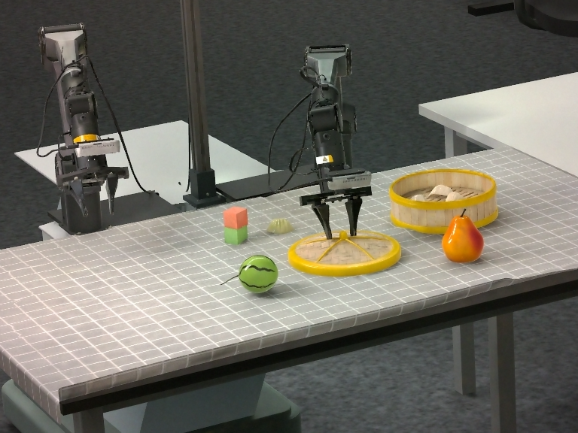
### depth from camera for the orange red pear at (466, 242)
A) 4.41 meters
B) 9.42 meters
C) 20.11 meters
A)

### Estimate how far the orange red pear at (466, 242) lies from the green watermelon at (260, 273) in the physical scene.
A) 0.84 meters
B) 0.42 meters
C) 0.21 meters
B)

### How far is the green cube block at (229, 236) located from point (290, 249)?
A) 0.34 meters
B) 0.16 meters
B)

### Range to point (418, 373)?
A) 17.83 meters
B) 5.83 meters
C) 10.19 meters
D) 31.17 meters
B)

